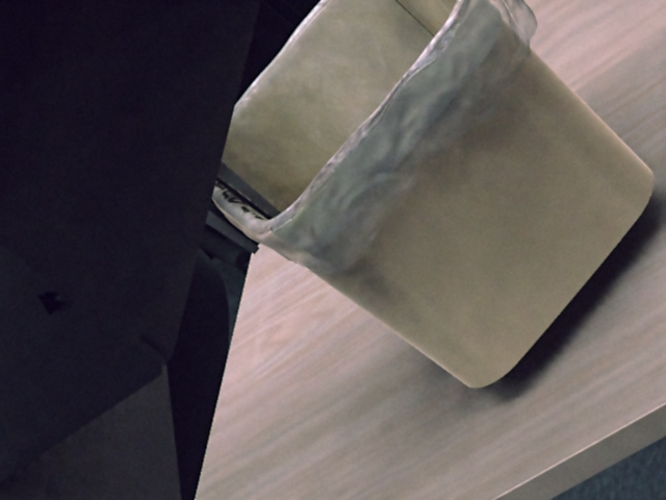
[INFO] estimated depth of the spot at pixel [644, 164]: 1.25 meters
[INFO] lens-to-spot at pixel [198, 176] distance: 0.65 meters
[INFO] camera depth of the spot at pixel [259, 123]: 1.31 meters
